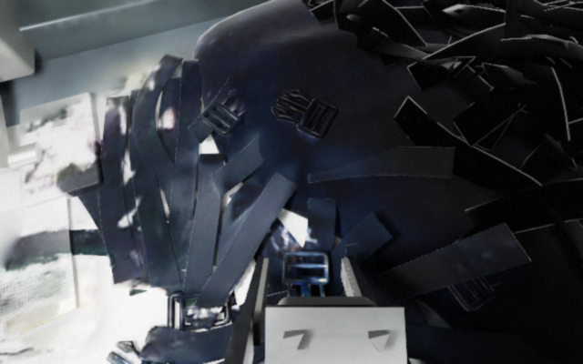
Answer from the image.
* **range to the dark strap at column 466, row 257:** 0.15 m
* **d(the point at column 5, row 271, the point at column 291, row 52):** 0.26 m
* **the strap slider buckle at column 188, row 312 distance from lens:** 0.20 m
* **more distant of the point at column 76, row 126 / the point at column 93, row 269:** the point at column 76, row 126
* **the strap slider buckle at column 188, row 312 to the point at column 93, row 269 dist:** 0.08 m
* **range to the point at column 212, row 185:** 0.23 m
* **depth reading for the point at column 21, row 236:** 0.22 m
